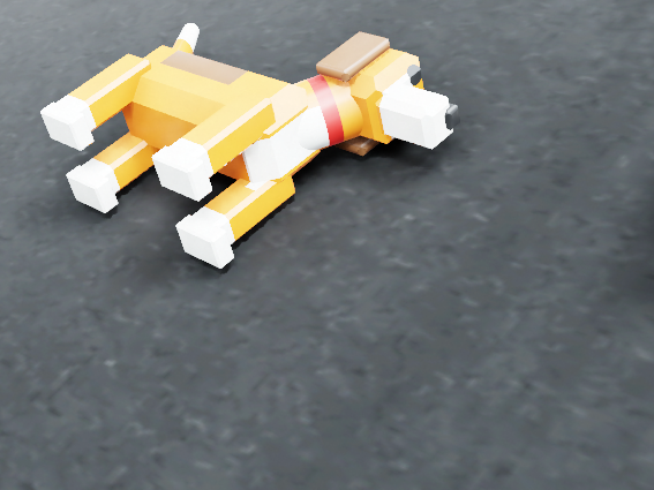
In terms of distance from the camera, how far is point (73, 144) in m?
0.154

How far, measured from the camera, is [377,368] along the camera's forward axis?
0.422ft

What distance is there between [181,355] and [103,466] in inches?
0.66

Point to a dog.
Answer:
(233,111)

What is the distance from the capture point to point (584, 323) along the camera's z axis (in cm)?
12.7

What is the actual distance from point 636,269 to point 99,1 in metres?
0.118

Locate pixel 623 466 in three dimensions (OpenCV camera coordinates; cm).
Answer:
(2.7, 2.0, 11.3)

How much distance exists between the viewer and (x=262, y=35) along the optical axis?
0.617 feet

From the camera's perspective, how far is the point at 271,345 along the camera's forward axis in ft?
0.443

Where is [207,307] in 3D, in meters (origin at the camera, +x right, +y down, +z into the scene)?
(-0.014, 0.007, 0.142)

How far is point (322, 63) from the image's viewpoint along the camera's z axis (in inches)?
5.92

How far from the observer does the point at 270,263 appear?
146mm

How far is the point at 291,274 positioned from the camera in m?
0.143
